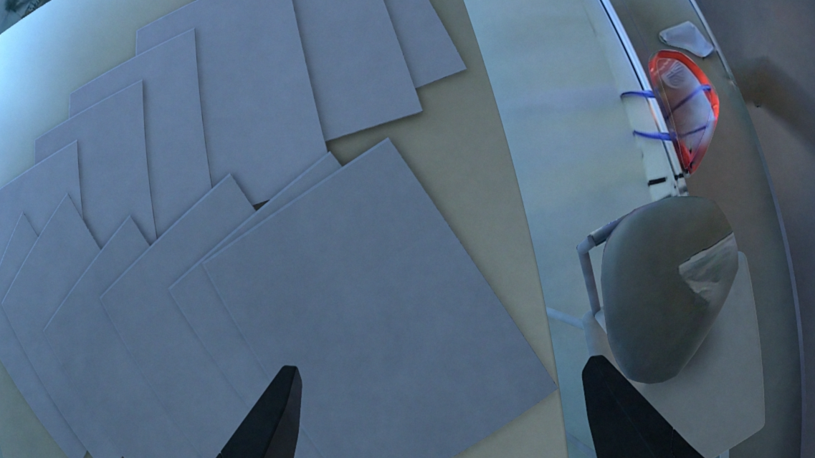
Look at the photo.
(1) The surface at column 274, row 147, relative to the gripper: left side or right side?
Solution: left
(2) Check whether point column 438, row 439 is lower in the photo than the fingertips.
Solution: yes
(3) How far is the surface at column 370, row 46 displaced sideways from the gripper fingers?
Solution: left 4.1 cm
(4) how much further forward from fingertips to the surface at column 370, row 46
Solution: 35.2 cm
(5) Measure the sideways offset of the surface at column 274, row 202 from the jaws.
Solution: left 12.8 cm
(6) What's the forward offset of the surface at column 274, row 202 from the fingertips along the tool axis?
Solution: 24.6 cm
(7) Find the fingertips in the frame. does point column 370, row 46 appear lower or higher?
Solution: higher
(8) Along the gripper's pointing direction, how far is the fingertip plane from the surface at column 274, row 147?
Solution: 28.6 cm
